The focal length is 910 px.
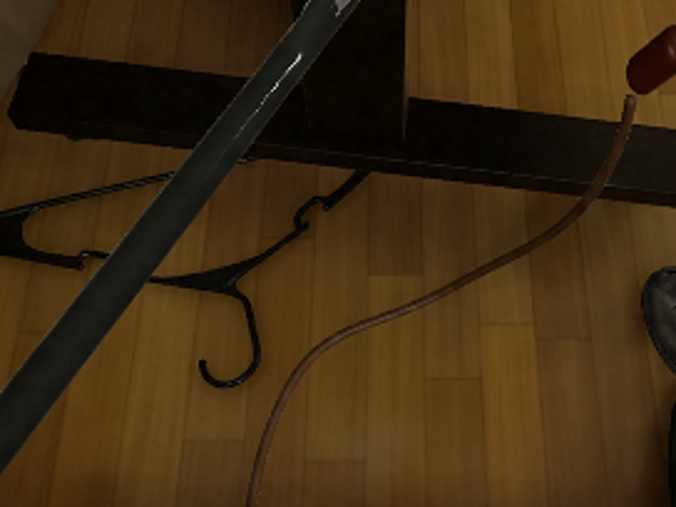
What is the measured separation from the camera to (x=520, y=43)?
99.4 centimetres

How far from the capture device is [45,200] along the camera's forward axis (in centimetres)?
93.6

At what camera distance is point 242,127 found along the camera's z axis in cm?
13.9

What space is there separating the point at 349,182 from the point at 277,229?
0.086m

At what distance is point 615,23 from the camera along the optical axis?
1001mm

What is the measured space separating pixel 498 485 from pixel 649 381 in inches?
6.80

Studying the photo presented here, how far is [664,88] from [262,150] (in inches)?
17.96

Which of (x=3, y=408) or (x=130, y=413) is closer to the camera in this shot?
(x=3, y=408)

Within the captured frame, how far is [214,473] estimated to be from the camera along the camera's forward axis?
81.6 cm

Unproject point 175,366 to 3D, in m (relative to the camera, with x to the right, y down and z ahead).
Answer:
(-0.144, 0.101, 0.858)

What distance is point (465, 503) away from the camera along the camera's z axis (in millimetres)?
793

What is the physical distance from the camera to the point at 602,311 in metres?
0.858

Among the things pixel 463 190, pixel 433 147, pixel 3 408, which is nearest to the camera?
pixel 3 408

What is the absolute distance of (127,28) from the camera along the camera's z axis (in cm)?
102.2

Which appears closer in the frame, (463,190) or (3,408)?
(3,408)

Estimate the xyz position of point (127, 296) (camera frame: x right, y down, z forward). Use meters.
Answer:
(-0.028, 0.006, 0.128)

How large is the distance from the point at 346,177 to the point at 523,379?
0.270 m

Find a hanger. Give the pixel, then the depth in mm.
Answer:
[227,279], 883 mm
